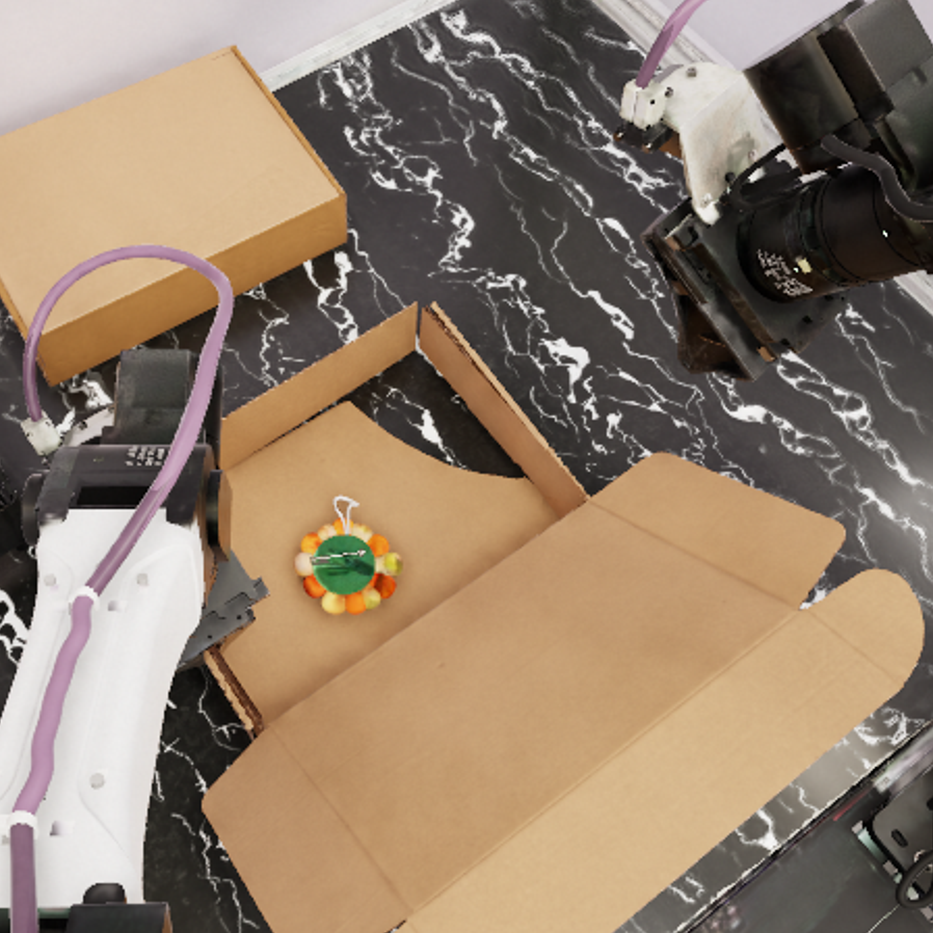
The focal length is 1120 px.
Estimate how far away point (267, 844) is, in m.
0.593
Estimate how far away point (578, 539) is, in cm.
70.7
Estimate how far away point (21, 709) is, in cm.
37.2
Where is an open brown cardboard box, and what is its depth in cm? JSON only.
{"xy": [387, 761], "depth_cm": 60.3}
